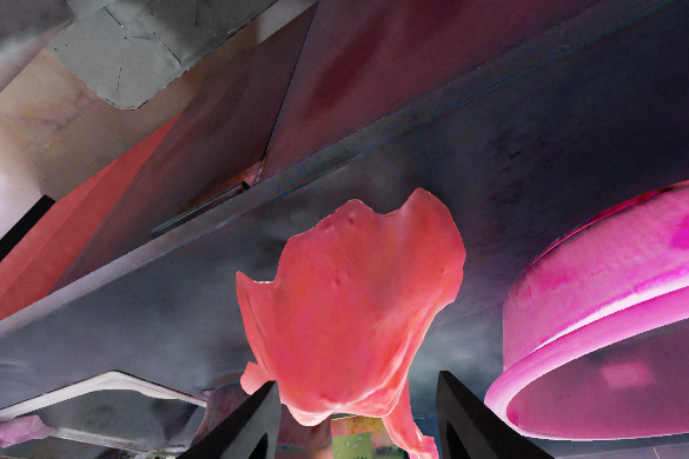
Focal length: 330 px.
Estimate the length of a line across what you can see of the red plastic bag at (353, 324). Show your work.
Physical size ≈ 12.2 cm
Endpoints: (240, 310), (424, 334)
Apparent size = √((424 - 240)² + (334 - 310)²) = 186 px
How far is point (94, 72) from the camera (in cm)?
64.0
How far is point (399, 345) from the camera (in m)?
0.215
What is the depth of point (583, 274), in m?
0.232
